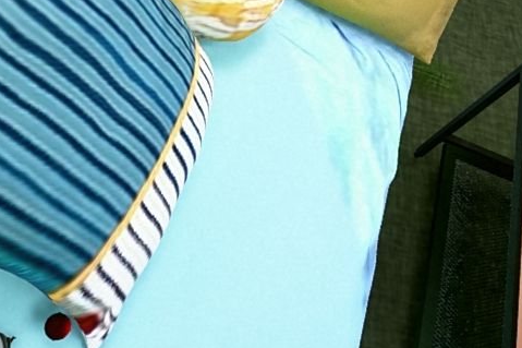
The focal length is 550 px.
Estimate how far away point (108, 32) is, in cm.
60.6
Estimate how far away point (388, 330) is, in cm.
125.9
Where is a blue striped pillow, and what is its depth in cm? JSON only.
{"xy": [62, 91], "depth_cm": 55.7}
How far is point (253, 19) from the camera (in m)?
0.85
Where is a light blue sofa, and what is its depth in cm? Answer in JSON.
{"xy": [294, 340], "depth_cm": 77.7}
